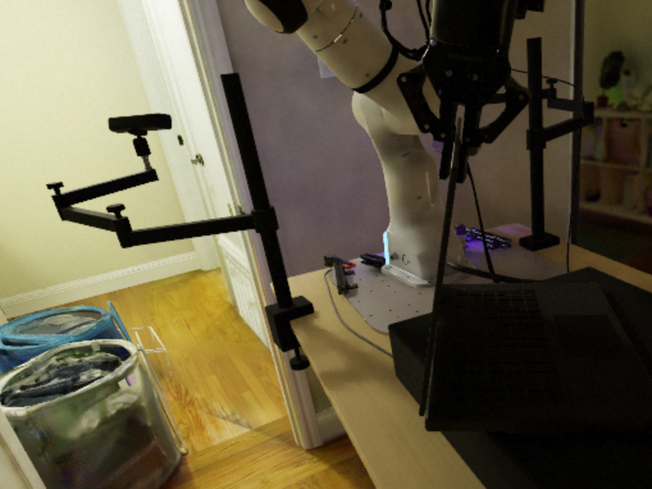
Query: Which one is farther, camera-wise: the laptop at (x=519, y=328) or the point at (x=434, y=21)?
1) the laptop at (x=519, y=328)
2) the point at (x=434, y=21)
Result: 1) the laptop at (x=519, y=328)
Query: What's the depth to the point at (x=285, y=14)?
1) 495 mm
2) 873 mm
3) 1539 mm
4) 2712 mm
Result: 2) 873 mm
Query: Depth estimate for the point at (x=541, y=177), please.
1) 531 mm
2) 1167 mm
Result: 2) 1167 mm
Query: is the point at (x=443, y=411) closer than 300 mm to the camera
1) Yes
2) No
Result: 2) No
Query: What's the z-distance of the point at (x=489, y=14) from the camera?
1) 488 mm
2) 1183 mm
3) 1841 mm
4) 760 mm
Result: 1) 488 mm
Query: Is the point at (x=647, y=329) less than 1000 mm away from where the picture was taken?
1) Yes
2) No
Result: 1) Yes
